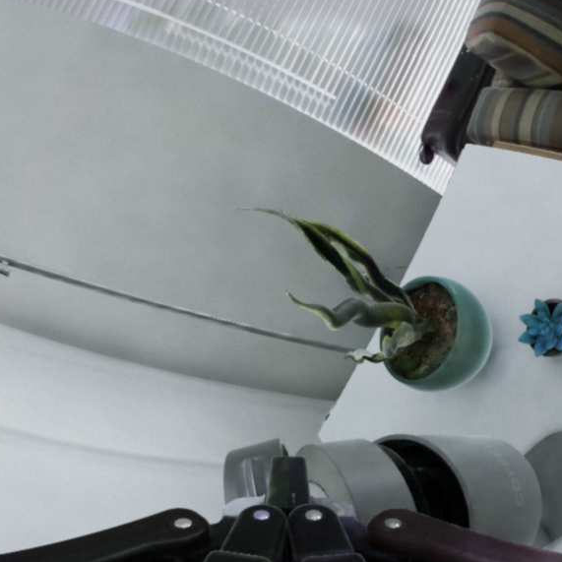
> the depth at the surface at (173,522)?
The surface at (173,522) sits 75 mm from the camera.
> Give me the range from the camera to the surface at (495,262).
The estimated depth of the surface at (495,262) from the camera is 464 mm.
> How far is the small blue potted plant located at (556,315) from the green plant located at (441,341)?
The vector from the small blue potted plant located at (556,315) to the green plant located at (441,341) has a length of 136 mm.
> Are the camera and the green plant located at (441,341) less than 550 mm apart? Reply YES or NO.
YES
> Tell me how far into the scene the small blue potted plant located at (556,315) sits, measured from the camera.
The distance between the camera and the small blue potted plant located at (556,315) comes out to 312 mm.
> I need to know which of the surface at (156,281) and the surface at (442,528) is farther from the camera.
When the surface at (156,281) and the surface at (442,528) are compared by camera distance, the farther is the surface at (156,281).
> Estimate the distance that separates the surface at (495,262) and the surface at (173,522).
The vector from the surface at (495,262) to the surface at (173,522) has a length of 508 mm.
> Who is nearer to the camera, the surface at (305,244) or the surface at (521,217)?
Looking at the surface at (305,244) and the surface at (521,217), what sits nearer the lens is the surface at (521,217).
